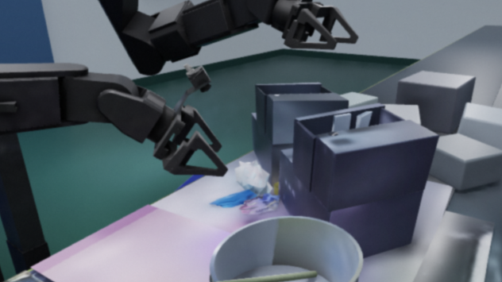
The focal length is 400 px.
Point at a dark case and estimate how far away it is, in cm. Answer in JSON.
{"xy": [374, 187], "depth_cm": 44.2}
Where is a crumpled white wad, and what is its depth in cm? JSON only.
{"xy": [249, 172], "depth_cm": 64.7}
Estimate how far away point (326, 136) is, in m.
0.45
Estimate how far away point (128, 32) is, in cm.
85.2
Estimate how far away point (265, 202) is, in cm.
60.4
